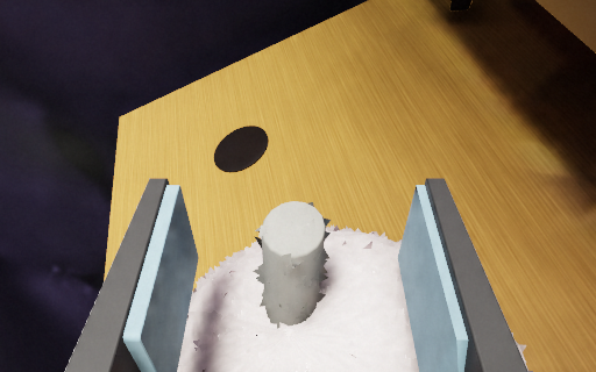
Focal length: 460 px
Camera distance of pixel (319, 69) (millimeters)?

482 mm.

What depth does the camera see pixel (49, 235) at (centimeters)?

74.3 cm.

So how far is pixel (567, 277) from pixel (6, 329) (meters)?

0.719 m.

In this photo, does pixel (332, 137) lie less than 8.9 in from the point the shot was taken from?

No.

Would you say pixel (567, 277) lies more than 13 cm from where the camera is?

Yes.

